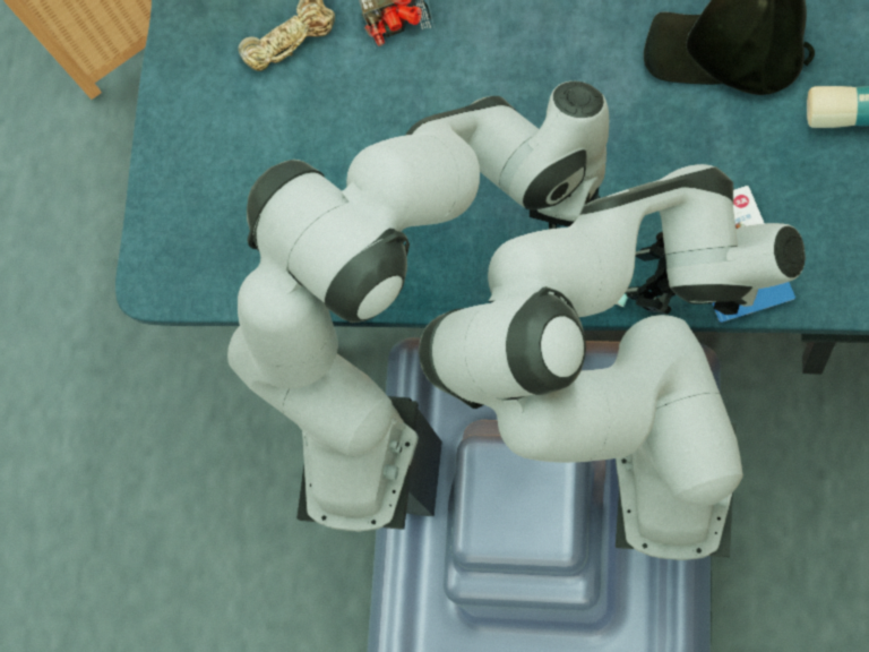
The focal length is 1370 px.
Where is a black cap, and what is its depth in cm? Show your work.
Position in the image: (719, 52)
Opposite edges: (644, 47), (813, 47)
Size in the image = 813 − 644 = 169 px
Real size ≈ 27.5 cm
Depth = focal length × real size ÷ size in the image = 1370 × 27.5 ÷ 169 = 222.9 cm
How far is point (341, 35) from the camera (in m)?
2.417
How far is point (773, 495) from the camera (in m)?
2.780
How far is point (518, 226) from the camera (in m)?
2.262
